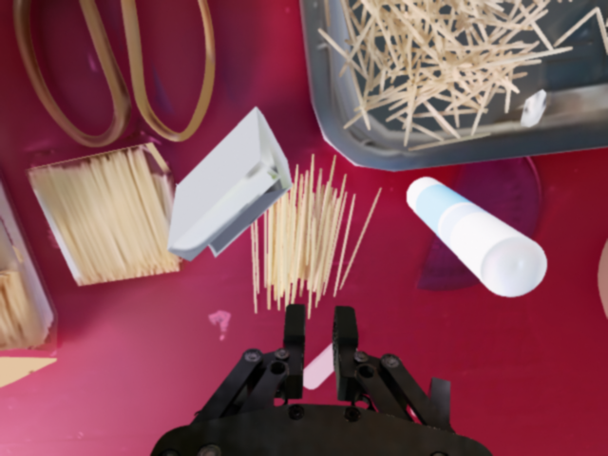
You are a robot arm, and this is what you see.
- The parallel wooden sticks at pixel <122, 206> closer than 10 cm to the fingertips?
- No
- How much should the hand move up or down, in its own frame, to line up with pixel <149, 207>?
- 1.9 cm up
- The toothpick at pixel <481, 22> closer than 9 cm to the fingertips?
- No
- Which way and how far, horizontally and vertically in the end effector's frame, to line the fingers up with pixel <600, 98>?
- 14.8 cm right, 7.4 cm up
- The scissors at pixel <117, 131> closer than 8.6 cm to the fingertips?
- No
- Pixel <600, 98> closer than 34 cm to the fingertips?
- Yes
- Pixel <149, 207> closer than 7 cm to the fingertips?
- No
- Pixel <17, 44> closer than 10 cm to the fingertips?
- No
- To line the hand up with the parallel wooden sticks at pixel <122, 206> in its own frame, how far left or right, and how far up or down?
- 10.7 cm left, 2.0 cm up
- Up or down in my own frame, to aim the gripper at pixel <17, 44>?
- Up
